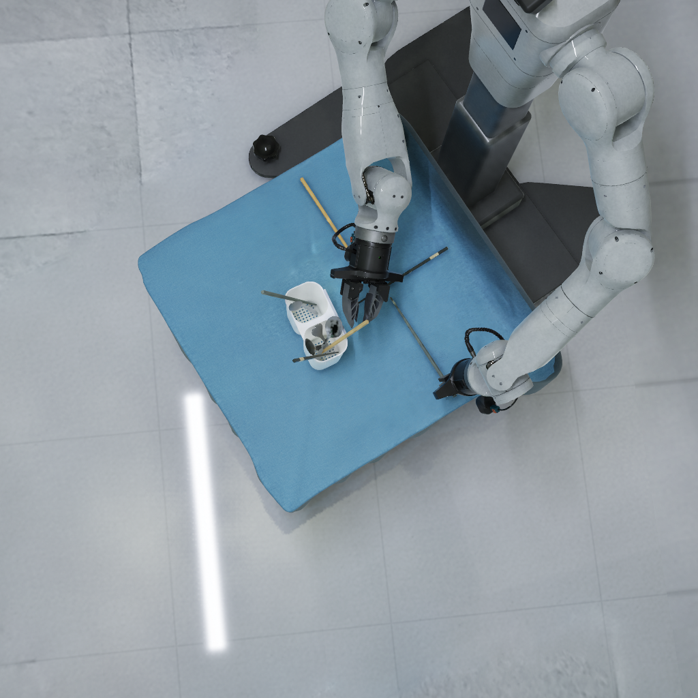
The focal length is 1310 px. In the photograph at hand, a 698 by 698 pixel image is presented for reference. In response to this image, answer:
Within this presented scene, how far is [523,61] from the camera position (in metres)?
2.165

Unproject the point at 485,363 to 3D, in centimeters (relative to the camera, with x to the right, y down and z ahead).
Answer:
(24.6, 2.6, 235.9)

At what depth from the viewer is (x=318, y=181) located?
272.5 cm

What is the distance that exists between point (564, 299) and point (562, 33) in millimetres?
470

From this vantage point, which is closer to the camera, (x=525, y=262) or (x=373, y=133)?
(x=373, y=133)

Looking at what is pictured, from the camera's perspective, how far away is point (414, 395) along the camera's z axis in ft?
8.691

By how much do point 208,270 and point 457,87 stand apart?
0.960m

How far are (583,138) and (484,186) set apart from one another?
887mm

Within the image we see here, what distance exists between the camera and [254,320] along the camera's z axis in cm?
266.1

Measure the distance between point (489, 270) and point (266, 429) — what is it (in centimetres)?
56.8

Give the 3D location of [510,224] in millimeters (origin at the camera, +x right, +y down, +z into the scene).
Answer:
(398, -306, 3219)

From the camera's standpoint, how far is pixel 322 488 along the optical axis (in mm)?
2603

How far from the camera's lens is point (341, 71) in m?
2.345

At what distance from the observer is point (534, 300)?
10.453 feet

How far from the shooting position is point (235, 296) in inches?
105.07

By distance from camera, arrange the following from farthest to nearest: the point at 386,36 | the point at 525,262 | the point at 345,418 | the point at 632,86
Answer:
the point at 525,262
the point at 345,418
the point at 386,36
the point at 632,86

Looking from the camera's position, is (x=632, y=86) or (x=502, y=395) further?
(x=502, y=395)

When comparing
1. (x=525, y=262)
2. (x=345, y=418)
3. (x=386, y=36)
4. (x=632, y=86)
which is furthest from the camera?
(x=525, y=262)

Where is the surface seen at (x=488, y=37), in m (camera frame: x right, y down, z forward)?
(0.239, -0.534, 2.244)

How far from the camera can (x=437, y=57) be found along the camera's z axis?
10.808ft

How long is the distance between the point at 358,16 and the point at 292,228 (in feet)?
1.842

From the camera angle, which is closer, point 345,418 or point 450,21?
point 345,418

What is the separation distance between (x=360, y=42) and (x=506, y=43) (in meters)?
0.266
